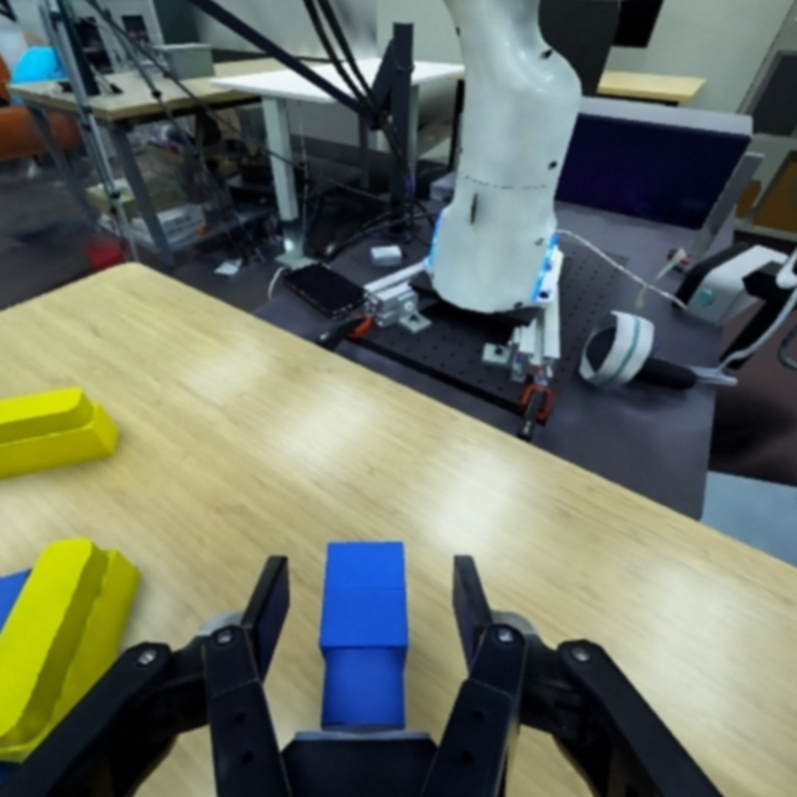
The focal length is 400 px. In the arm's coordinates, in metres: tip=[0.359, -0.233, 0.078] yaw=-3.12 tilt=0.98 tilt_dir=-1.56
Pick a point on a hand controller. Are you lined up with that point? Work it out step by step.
Hand controller: at (616, 350)
Going straight down, the gripper lands at: (372, 594)
Offset right in the image: about 0.257 m
Offset up in the image: about 0.278 m
Image right, in the arm's axes = (cos(yaw), sin(yaw)) = (cos(-3.12), sin(-3.12)) = (-1.000, -0.022)
Image up, in the arm's axes = (-sin(yaw), cos(yaw)) = (0.022, -1.000)
Move = offset right * image right + offset up * image up = 0.257 * (-1.000, -0.022) + 0.278 * (0.022, -1.000) = (-0.251, -0.284) m
Target = tip + move = (0.359, -0.233) + (-0.251, -0.284) = (0.108, -0.517) m
Distance to move = sqrt((-0.251)^2 + (-0.284)^2) = 0.379 m
Lined up (within 0.02 m)? 0.379 >= 0.02, so no
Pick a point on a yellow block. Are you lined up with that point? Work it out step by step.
Yellow block: at (77, 432)
Going straight down, the gripper lands at: (372, 594)
Offset right in the image: about -0.241 m
Offset up in the image: about 0.145 m
Image right, in the arm's axes = (cos(yaw), sin(yaw)) = (cos(-3.12), sin(-3.12)) = (-1.000, -0.022)
Image up, in the arm's axes = (-sin(yaw), cos(yaw)) = (0.022, -1.000)
Move = offset right * image right + offset up * image up = -0.241 * (-1.000, -0.022) + 0.145 * (0.022, -1.000) = (0.244, -0.140) m
Target = tip + move = (0.359, -0.233) + (0.244, -0.140) = (0.603, -0.373) m
Distance to move = sqrt(0.244^2 + (-0.140)^2) = 0.281 m
Lined up (within 0.02 m)? 0.281 >= 0.02, so no
